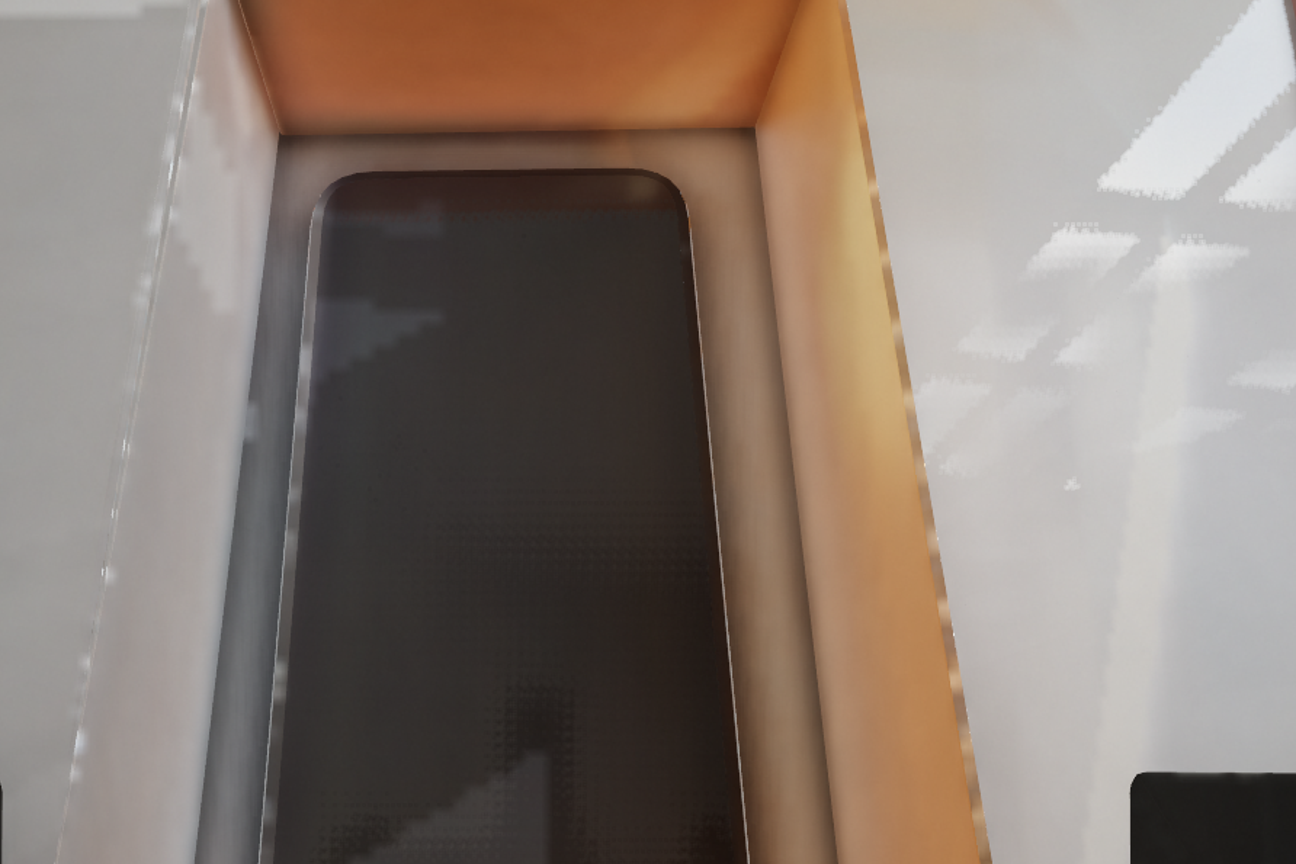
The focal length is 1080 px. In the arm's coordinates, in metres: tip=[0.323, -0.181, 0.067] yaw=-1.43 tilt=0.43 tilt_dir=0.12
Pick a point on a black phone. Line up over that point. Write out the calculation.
Black phone: at (557, 641)
Spot straight below the gripper: (548, 847)
Error right in the image ~ 0.002 m
Error up in the image ~ 0.035 m
Image right, in the arm's axes = (cos(yaw), sin(yaw)) = (cos(-1.43), sin(-1.43)) = (0.140, -0.990)
Image up, in the arm's axes = (-sin(yaw), cos(yaw)) = (0.990, 0.140)
Move = error right * image right + error up * image up = 0.002 * (0.140, -0.990) + 0.035 * (0.990, 0.140) = (0.035, 0.003) m
Goal = tip + move = (0.323, -0.181) + (0.035, 0.003) = (0.358, -0.178) m
Length of the move = sqrt(0.035**2 + 0.003**2) = 0.035 m
Lined up before moving (within 0.02 m)? 0.035 >= 0.02, so no
